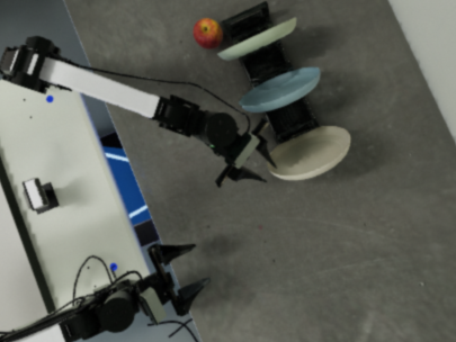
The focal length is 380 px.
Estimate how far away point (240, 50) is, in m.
0.79
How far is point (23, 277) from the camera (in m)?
0.94
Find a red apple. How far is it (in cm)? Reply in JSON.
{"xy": [205, 38], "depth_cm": 91.2}
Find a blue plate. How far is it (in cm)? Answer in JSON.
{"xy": [306, 77], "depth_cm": 90.2}
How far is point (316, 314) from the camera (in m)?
0.93
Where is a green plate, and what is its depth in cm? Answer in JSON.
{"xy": [264, 41], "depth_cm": 78.0}
